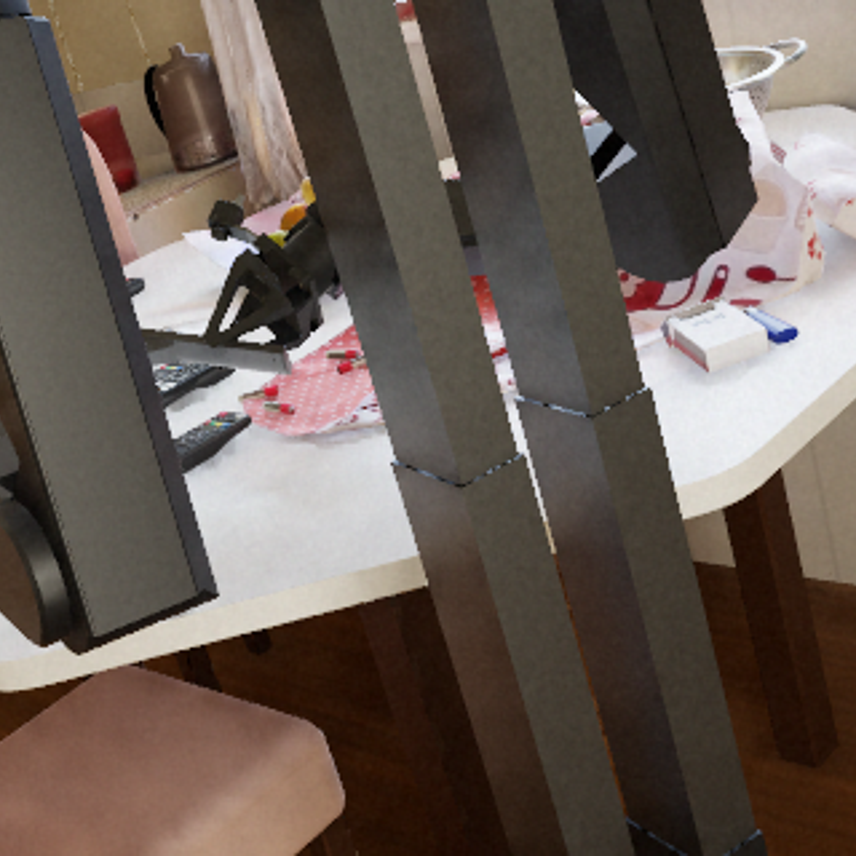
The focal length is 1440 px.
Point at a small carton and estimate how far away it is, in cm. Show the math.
Position in the image: (710, 349)
Edges: (676, 347), (756, 321)
Size in the image = √((756 − 676)² + (347 − 321)²) = 84 px
Physical size ≈ 7.1 cm
Depth = focal length × physical size / size in the image = 1440 × 7.1 / 84 = 121.7 cm
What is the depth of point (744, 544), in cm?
179.6
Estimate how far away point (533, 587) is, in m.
0.830
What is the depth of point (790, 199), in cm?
130.8
